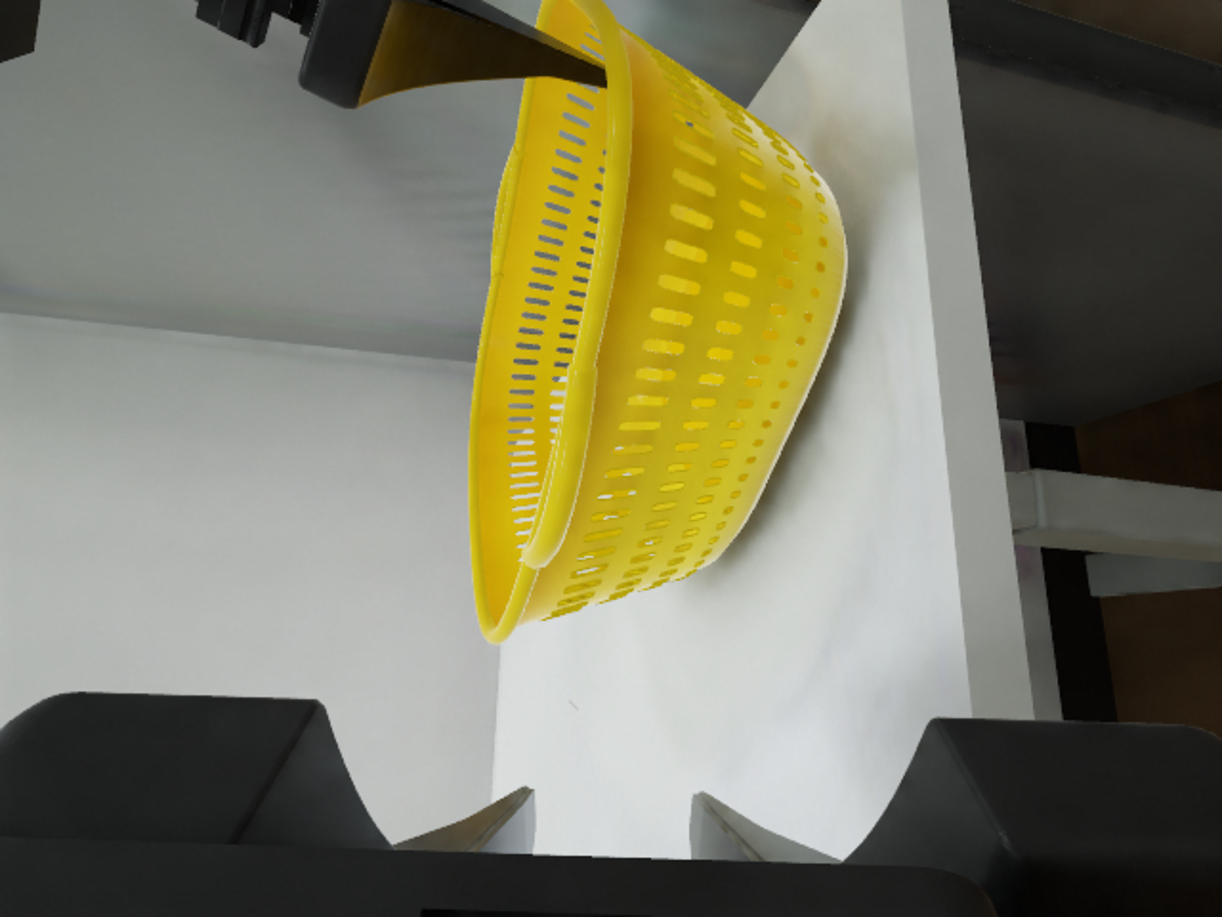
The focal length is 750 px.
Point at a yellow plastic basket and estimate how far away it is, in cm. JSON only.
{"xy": [705, 434], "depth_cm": 20.7}
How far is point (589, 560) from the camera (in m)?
0.220
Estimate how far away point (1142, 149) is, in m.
0.439
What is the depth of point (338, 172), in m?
0.456
